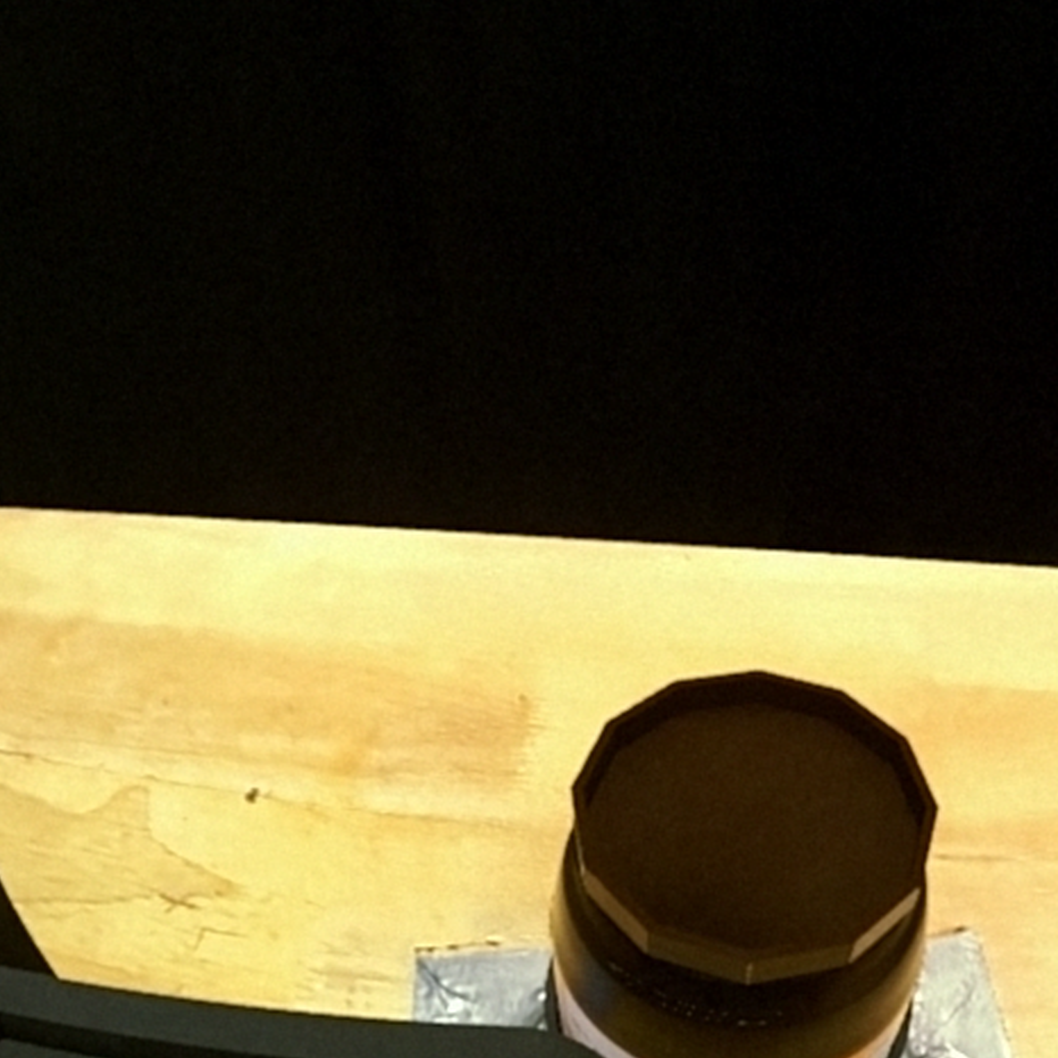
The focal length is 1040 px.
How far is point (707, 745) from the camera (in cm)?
18.5
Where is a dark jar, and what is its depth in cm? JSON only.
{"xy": [752, 920], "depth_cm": 15.6}
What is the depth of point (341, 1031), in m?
0.040
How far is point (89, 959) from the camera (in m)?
0.274
